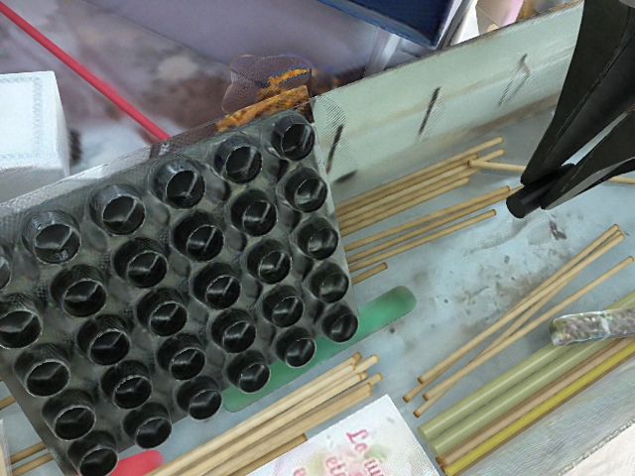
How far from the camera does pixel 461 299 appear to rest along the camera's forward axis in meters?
0.320

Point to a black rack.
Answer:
(155,304)

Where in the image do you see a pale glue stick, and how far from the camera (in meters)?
[535,364], 0.304 meters

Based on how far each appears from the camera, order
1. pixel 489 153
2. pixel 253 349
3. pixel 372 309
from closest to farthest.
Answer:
pixel 253 349, pixel 372 309, pixel 489 153

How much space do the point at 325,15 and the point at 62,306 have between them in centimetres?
14.6

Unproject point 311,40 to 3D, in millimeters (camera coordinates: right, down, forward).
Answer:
(-3, -81, 280)

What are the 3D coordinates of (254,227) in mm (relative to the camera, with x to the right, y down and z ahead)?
(-23, -4, 253)

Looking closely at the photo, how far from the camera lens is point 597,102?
0.779 feet

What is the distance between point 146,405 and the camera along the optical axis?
26.1 cm

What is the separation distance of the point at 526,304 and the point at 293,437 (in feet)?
0.407

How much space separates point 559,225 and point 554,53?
8.5 cm

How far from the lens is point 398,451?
0.930 feet

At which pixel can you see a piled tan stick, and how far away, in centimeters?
[363, 364], 28.9 centimeters

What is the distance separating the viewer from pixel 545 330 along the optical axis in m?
0.320

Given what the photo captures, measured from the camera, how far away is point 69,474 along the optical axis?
26.0 cm

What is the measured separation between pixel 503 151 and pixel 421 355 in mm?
123

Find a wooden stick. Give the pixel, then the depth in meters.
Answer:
(397, 249), 0.323 meters

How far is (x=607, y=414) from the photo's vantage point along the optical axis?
23.6cm

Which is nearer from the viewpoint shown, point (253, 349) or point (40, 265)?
point (40, 265)

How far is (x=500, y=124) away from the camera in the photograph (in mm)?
365

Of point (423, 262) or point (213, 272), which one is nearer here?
point (213, 272)
